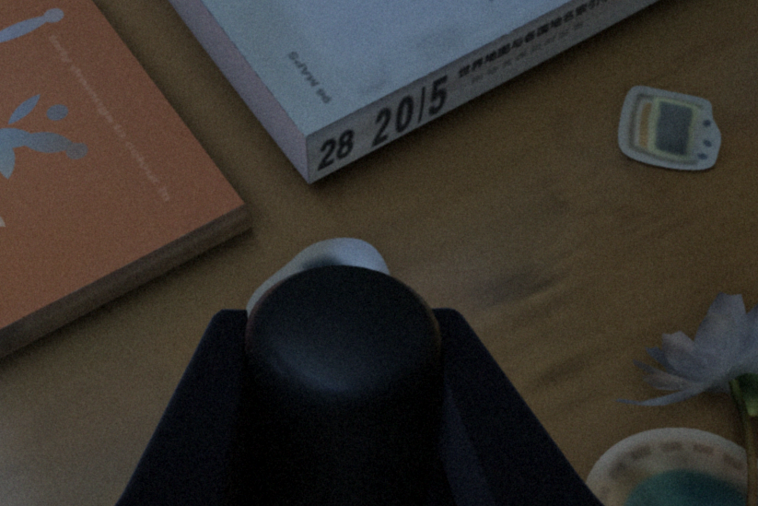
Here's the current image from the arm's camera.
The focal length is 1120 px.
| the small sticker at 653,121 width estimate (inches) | 1.4 |
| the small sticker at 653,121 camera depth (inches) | 15.9 |
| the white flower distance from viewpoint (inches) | 13.2 |
